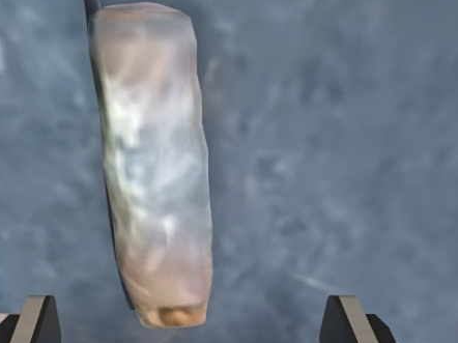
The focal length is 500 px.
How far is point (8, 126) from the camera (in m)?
0.219
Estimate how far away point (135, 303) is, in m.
0.251
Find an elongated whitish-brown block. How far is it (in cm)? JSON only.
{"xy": [133, 68], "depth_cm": 19.1}
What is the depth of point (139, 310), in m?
0.254
